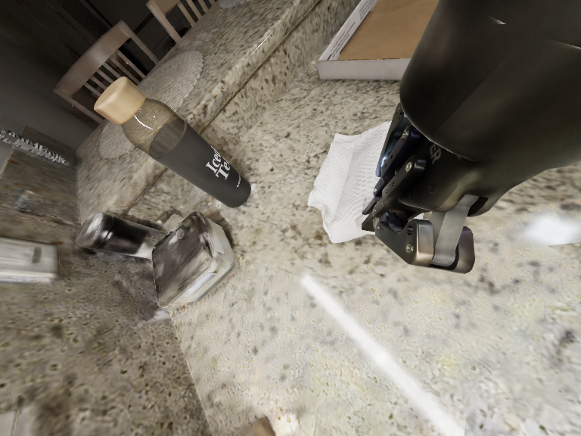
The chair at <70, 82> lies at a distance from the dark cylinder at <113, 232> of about 108.7 centimeters.
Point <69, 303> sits 24.2 centimeters from the camera.
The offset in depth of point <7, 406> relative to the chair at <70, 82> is -67.7 centimeters.
